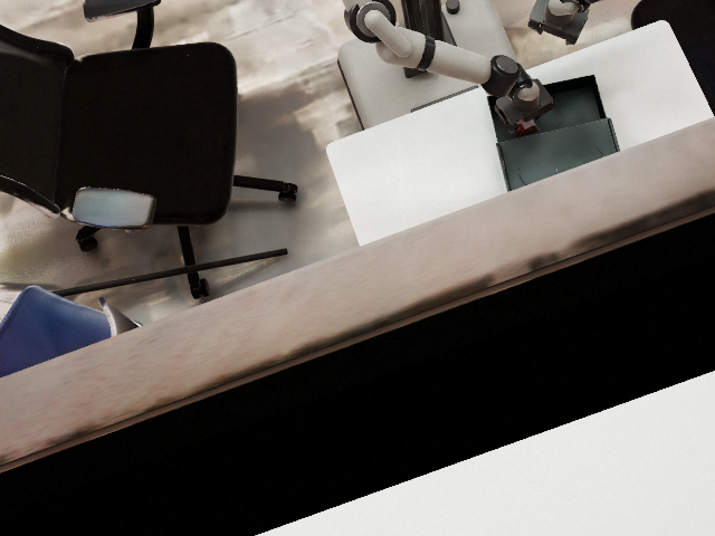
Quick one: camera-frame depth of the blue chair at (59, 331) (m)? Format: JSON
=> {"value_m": 2.69}
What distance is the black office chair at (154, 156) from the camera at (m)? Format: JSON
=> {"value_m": 2.73}
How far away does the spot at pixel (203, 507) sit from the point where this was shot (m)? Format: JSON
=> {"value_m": 2.05}
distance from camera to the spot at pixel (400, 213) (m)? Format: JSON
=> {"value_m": 2.28}
